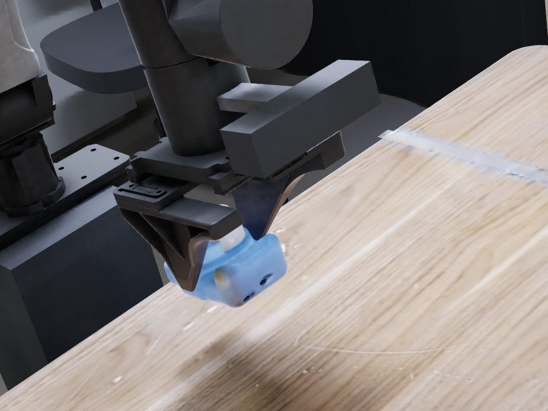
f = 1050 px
Depth comparison between the surface at (345,199) and the surface at (490,402): which is farther?
The surface at (345,199), I'd say.
Q: distance between the surface at (345,199) and the surface at (490,402)?
285 millimetres
If I'm looking through this camera, how far away is the surface at (434,271)?
The surface at (434,271) sits about 777 millimetres away.
what depth is the surface at (188,410) at
Roughly 701 millimetres.
How long would a straight line from the surface at (166,100) to the surface at (104,56) be?
Roughly 1925 millimetres in a straight line.
How far does the surface at (360,406) sit from the surface at (188,410)?
They're about 117 millimetres apart.
Report the depth value at the surface at (104,56).
Around 2469 millimetres.
depth of the surface at (166,100)
It's 596 millimetres away.
